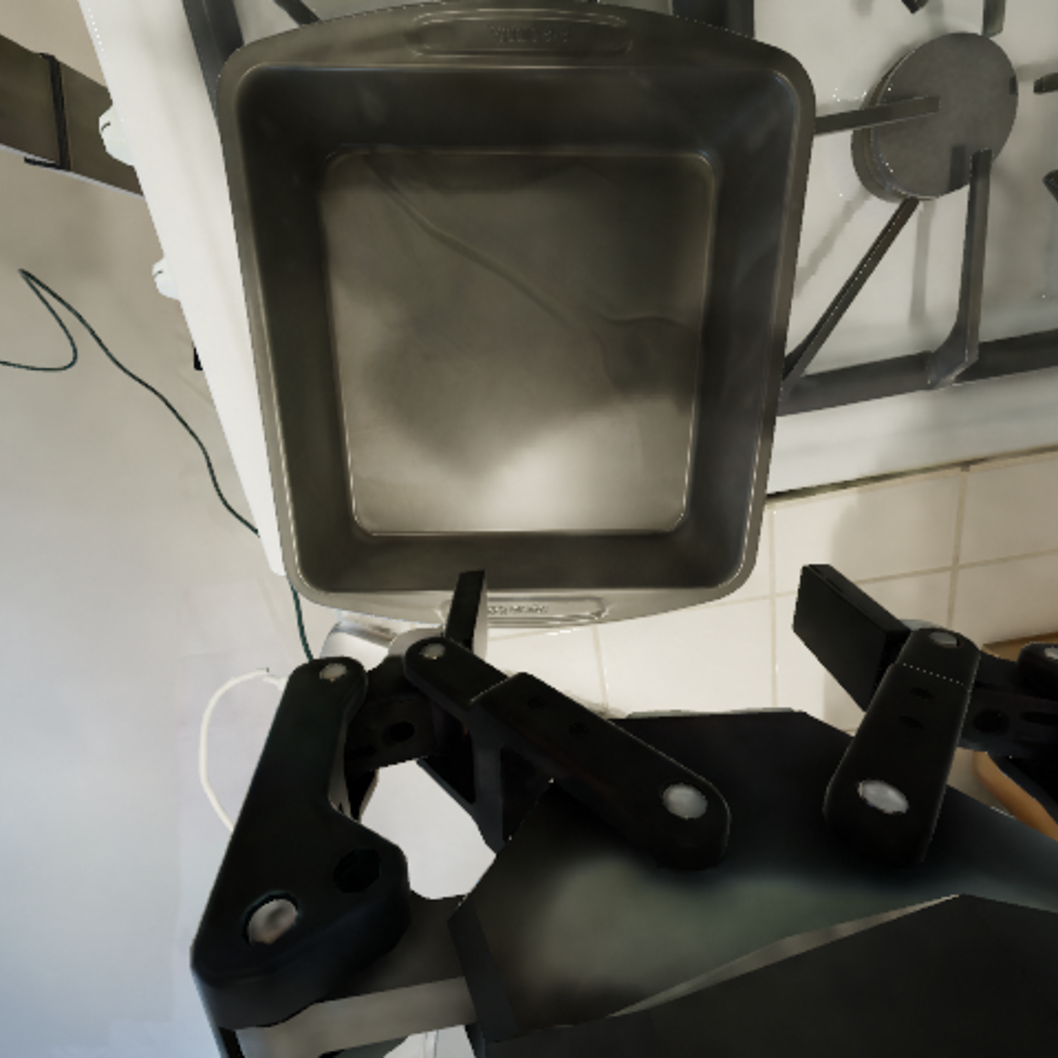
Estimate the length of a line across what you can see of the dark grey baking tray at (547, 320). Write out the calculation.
True size ≈ 21.8 cm
Edges: (247, 314), (790, 314)
Apparent size = 790 - 247 = 543 px
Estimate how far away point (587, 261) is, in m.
0.266
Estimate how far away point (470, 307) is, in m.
0.270
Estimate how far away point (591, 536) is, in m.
0.306
